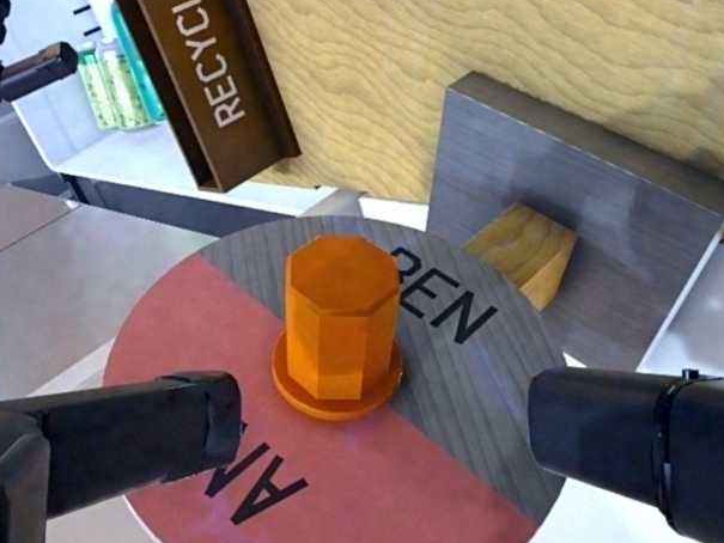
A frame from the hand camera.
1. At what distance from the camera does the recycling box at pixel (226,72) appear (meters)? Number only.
0.316
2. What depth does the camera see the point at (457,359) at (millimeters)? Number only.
171
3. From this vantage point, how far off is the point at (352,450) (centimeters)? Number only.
15.1
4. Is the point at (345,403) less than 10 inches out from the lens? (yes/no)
Yes.
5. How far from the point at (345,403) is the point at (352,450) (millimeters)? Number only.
11
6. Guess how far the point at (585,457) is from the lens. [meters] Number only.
0.109
